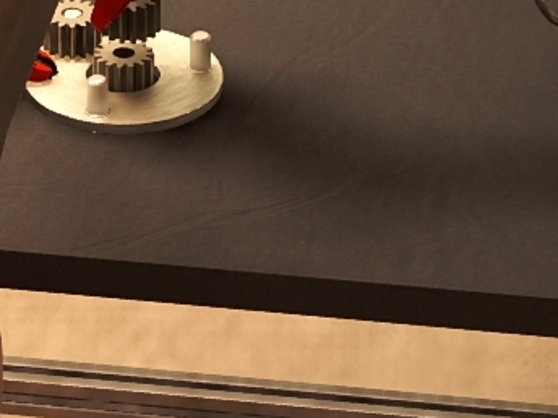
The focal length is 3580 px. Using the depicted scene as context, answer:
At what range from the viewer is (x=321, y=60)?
8.187 ft

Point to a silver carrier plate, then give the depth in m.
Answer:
[190,91], 2.438 m

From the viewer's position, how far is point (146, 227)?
2.303 m

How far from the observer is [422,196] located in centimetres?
234.3

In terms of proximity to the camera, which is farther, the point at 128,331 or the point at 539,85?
the point at 128,331

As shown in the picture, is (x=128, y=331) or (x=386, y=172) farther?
(x=128, y=331)

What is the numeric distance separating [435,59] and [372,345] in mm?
1325

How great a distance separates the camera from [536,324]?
2255 millimetres

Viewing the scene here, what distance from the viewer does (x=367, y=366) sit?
12.363 ft

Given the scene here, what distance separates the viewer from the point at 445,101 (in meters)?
2.451

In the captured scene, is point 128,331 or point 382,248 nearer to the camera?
point 382,248

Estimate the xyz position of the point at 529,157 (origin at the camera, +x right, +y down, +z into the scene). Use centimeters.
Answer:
(16.7, -3.4, 238.9)

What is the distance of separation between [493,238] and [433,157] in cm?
10.6

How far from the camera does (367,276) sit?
2260mm

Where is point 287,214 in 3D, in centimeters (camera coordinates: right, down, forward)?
(0.6, 0.4, 232.1)

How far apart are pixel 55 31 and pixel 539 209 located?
37.2cm

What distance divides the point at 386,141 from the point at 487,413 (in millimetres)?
880

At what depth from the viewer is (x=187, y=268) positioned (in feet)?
7.433
